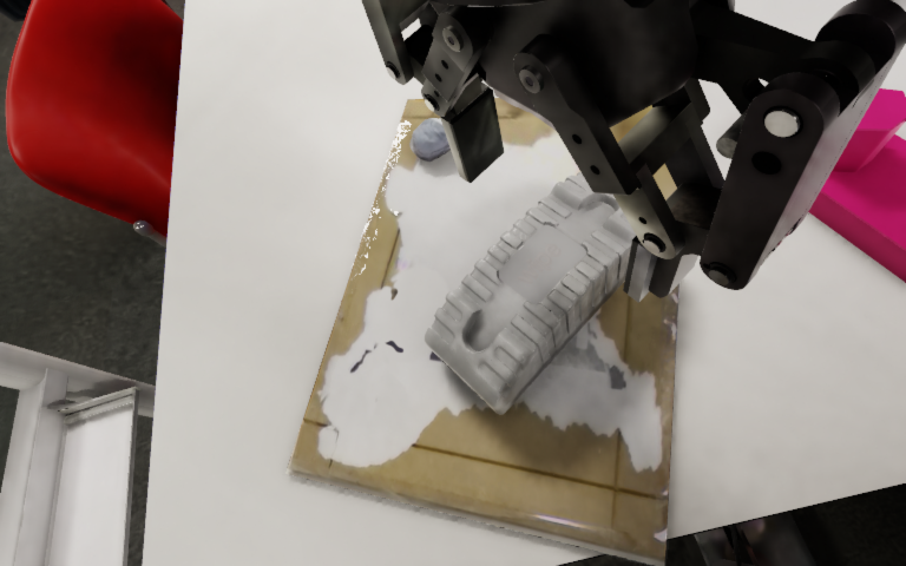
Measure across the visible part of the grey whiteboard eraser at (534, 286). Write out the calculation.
Actual size: about 6.8 cm
Edge pixels: (490, 246), (581, 328)
Size in the image = sqrt((581 - 490)^2 + (328 - 246)^2) = 122 px
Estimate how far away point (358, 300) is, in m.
0.320
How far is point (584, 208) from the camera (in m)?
0.260
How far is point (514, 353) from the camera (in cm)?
22.9
